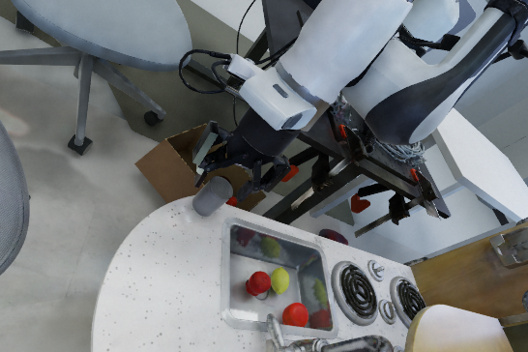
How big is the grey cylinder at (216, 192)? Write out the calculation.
Actual size ≈ 7.3 cm
Edges: (196, 212), (228, 181)
Size in pixels = √((228 - 196)² + (212 - 181)²) = 45 px
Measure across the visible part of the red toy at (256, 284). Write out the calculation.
Actual size ≈ 5.0 cm
Edges: (248, 293), (267, 274)
Size in pixels = √((267 - 248)² + (293 - 274)²) = 27 px
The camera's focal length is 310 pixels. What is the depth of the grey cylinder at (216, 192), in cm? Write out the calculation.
Depth = focal length × actual size / size in pixels = 310 × 7.3 / 45 = 50.3 cm
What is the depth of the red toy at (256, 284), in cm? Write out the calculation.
Depth = focal length × actual size / size in pixels = 310 × 5.0 / 27 = 57.4 cm
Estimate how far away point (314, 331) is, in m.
0.539
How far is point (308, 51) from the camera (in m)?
0.341
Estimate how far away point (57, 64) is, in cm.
104.1
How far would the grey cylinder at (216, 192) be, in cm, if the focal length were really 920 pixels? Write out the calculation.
Depth = focal length × actual size / size in pixels = 920 × 7.3 / 45 = 149.2 cm
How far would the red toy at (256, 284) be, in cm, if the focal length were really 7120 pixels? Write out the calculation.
Depth = focal length × actual size / size in pixels = 7120 × 5.0 / 27 = 1318.5 cm
